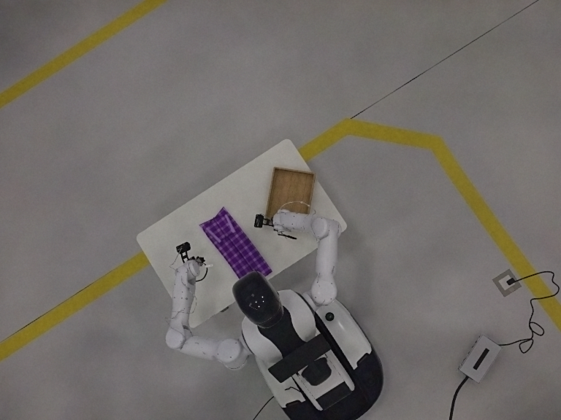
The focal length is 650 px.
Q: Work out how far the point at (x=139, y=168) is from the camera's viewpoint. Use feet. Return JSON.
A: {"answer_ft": 14.1}
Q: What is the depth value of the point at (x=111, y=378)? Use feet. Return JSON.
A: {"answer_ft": 13.4}
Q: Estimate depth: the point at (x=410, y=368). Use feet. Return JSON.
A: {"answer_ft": 12.7}
